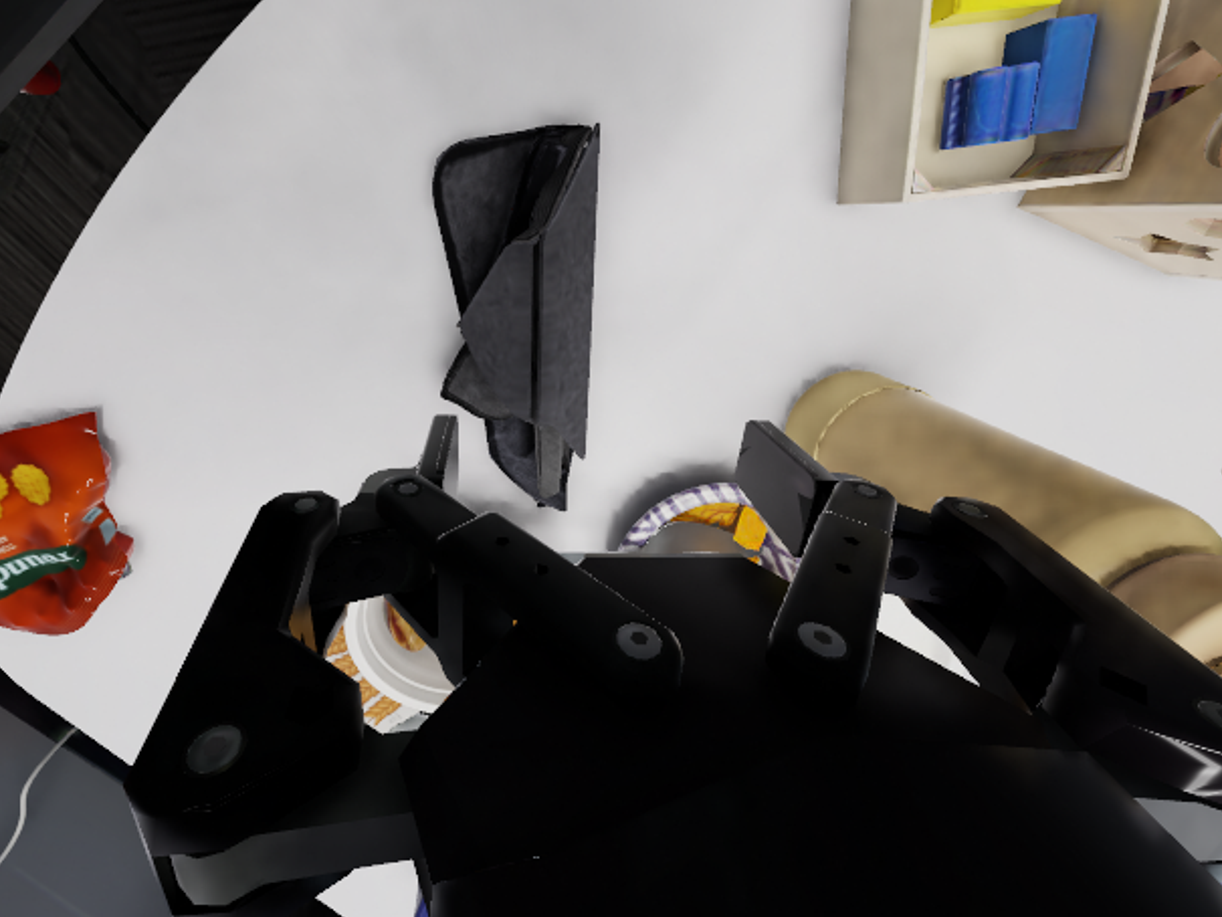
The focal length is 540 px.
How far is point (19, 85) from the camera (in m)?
0.241
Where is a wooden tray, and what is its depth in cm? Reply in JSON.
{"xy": [883, 164], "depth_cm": 31.1}
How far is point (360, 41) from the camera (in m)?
0.312
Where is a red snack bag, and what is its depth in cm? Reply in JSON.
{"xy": [45, 512], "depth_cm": 35.6}
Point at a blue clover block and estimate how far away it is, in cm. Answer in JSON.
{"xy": [972, 108], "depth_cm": 31.4}
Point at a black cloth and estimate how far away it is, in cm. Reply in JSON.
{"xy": [538, 398], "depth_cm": 32.4}
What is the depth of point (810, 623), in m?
0.075
